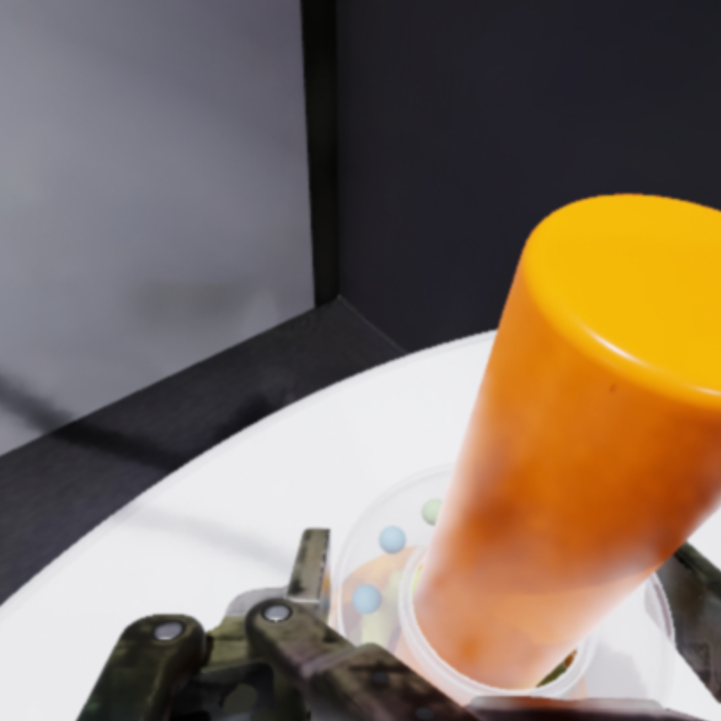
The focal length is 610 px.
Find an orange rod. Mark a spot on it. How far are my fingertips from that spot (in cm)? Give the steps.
Where the fingertips would meet: pixel (483, 547), depth: about 17.1 cm
Orange rod: pixel (624, 460), depth: about 7.2 cm
Ahead = object depth - fingertip depth = 7.2 - 17.1 = -9.9 cm
Right of the fingertips: about -0.2 cm
Down from the fingertips: about -3.0 cm
Distance = sqrt(ahead^2 + right^2 + down^2) = sqrt((-9.9)^2 + (-0.2)^2 + (-3.0)^2) = 10.3 cm
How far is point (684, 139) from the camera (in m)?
0.957
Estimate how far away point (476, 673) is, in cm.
13.4
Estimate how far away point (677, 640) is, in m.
0.144
